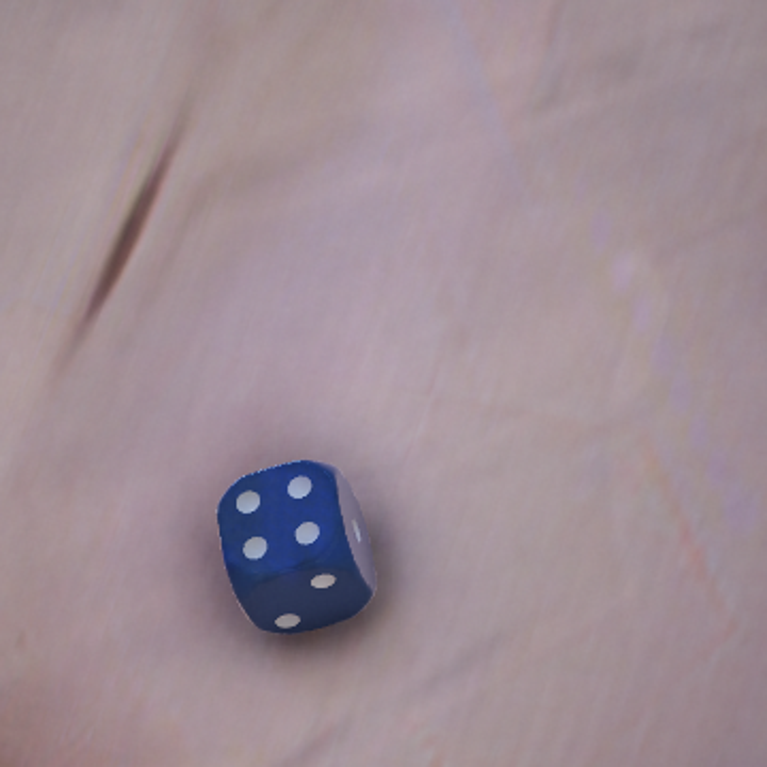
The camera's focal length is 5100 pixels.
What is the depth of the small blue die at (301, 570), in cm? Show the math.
Actual size ≈ 1.8 cm
Edges: (275, 466), (316, 628)
Size in pixels = √((316 - 275)² + (628 - 466)²) = 167 px
Depth = focal length · actual size / size in pixels = 5100 · 1.8 / 167 = 55.0 cm
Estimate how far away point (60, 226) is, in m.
0.60
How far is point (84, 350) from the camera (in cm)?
59.0
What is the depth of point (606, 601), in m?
0.55
